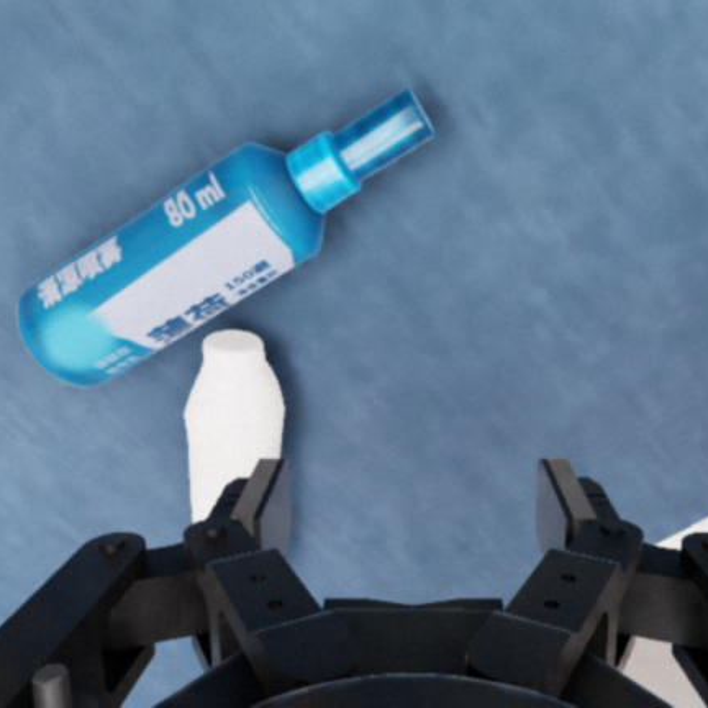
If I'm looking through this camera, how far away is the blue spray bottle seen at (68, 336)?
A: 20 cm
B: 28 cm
B
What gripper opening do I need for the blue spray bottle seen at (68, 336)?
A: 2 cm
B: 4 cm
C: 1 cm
B
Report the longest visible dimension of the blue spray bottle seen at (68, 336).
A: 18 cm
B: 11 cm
B
